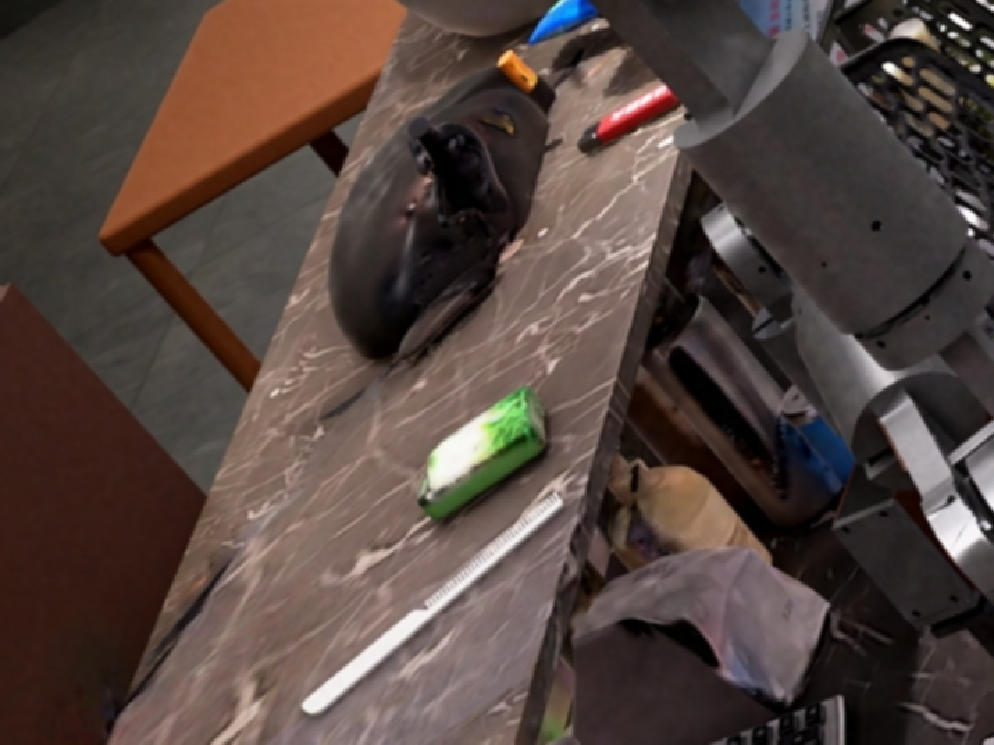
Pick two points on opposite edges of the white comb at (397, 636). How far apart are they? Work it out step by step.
Actual size: about 18.4 cm
Opposite edges: (306, 712), (561, 500)
Size in the image = sqrt((561 - 306)^2 + (712 - 500)^2) = 332 px
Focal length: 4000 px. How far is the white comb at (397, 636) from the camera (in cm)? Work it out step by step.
Distance from the camera = focal length * actual size / size in the image = 4000 * 18.4 / 332 = 221.7 cm
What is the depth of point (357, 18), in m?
4.667
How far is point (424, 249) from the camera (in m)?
2.565
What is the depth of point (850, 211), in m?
1.854
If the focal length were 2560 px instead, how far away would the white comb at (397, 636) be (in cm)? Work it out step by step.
Distance from the camera = focal length * actual size / size in the image = 2560 * 18.4 / 332 = 141.9 cm
